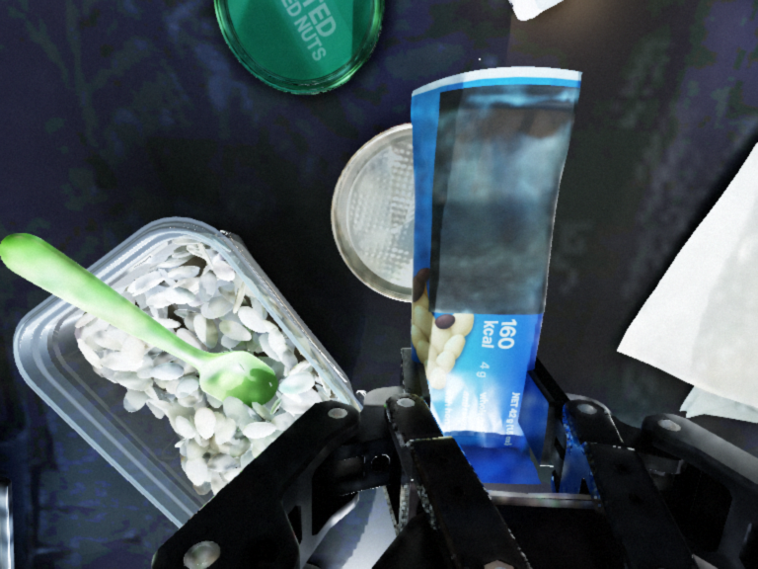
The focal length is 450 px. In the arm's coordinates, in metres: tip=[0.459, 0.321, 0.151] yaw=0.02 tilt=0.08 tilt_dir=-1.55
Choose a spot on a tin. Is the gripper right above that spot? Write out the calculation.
Tin: at (350, 257)
Going straight down, the gripper lands at: (434, 268)
Offset right in the image ≈ -0.049 m
Offset up in the image ≈ 0.024 m
Image right, in the arm's axes = (cos(yaw), sin(yaw)) = (cos(0.02), sin(0.02)) = (1.000, 0.020)
Image up, in the arm's axes = (-sin(yaw), cos(yaw)) = (-0.020, 1.000)
Move = offset right × image right + offset up × image up = -0.049 × (1.000, 0.020) + 0.024 × (-0.020, 1.000) = (-0.049, 0.023) m
New position = tip + move = (0.459, 0.321) + (-0.049, 0.023) = (0.410, 0.344) m
Length of the move = √((-0.049)² + 0.023²) = 0.054 m
Lined up (within 0.02 m)? 0.054 ≥ 0.02, so no
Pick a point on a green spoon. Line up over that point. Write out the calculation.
Green spoon: at (84, 284)
Going straight down, the gripper lands at: (434, 268)
Offset right in the image ≈ -0.174 m
Offset up in the image ≈ 0.011 m (measured parallel to the ground, though from here the point appears below the landing spot)
Image right, in the arm's axes = (cos(yaw), sin(yaw)) = (cos(0.02), sin(0.02)) = (1.000, 0.020)
Image up, in the arm's axes = (-sin(yaw), cos(yaw)) = (-0.020, 1.000)
Move = offset right × image right + offset up × image up = -0.174 × (1.000, 0.020) + 0.011 × (-0.020, 1.000) = (-0.174, 0.008) m
New position = tip + move = (0.459, 0.321) + (-0.174, 0.008) = (0.285, 0.329) m
Length of the move = √((-0.174)² + 0.008²) = 0.174 m
Lined up to begin with (within 0.02 m)? 0.174 ≥ 0.02, so no
